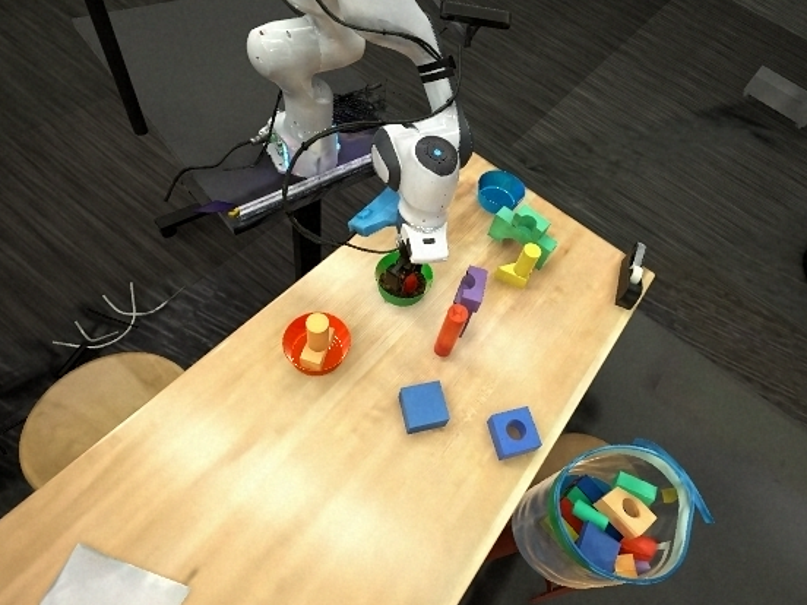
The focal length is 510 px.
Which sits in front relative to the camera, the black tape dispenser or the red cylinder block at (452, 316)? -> The closer one is the red cylinder block.
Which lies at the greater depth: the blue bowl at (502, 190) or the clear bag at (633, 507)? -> The blue bowl is more distant.
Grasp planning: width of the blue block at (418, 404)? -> Maybe 80 millimeters.
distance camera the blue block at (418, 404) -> The blue block at (418, 404) sits about 918 millimeters away.
